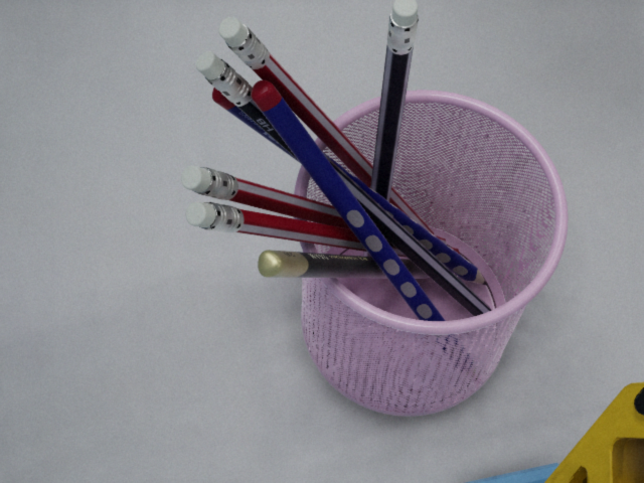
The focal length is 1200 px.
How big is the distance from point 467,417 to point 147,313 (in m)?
0.13

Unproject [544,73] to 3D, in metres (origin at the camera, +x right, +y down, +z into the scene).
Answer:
(0.097, -0.073, 0.525)

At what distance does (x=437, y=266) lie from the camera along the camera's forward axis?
430 millimetres

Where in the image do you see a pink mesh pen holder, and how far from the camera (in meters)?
(371, 316), 0.367 meters

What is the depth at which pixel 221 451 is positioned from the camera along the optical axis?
44.5cm

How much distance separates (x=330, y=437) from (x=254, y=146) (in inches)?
5.10

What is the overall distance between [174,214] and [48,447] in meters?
0.11

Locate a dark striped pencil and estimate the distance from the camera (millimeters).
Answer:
(399, 73), 334 millimeters

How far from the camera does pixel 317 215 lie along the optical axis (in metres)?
0.38

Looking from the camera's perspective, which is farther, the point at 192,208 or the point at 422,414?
the point at 422,414

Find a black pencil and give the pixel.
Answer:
[364, 266]

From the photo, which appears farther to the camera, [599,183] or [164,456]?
[599,183]

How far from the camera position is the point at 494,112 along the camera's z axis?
15.78 inches

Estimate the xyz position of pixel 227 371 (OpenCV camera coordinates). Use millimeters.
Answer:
(-36, 50, 459)

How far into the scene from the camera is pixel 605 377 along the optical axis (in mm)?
462

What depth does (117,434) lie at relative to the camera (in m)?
0.45

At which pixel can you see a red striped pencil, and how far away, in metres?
(299,229), 0.358 metres

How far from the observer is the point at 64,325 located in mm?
465

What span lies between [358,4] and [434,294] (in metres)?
0.14

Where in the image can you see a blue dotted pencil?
[309,161]

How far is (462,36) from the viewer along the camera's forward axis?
1.746 feet

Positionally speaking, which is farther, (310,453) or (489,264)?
(489,264)
